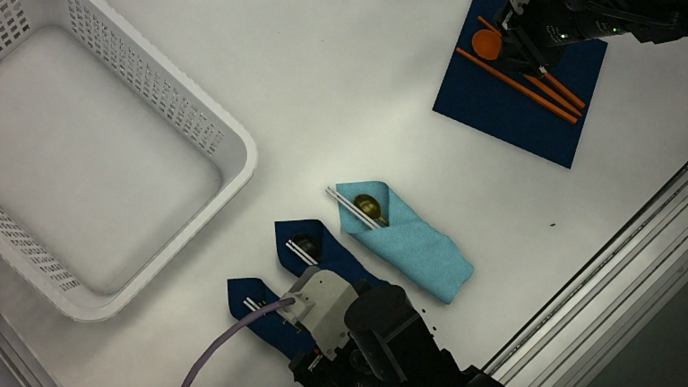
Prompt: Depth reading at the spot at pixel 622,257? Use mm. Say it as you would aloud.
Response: Nine hundred eighty-one millimetres.

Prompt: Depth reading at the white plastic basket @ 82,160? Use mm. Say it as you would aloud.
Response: Eight hundred eighty-nine millimetres.

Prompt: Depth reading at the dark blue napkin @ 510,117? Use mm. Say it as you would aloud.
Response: Nine hundred ninety-nine millimetres.

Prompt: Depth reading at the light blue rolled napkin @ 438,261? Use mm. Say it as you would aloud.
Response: Nine hundred eleven millimetres.

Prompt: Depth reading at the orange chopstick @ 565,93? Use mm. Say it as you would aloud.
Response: One thousand sixteen millimetres.

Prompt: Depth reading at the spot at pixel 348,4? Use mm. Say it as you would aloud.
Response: One thousand three millimetres.

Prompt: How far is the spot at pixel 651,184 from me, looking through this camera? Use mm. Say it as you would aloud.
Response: One thousand fifteen millimetres.

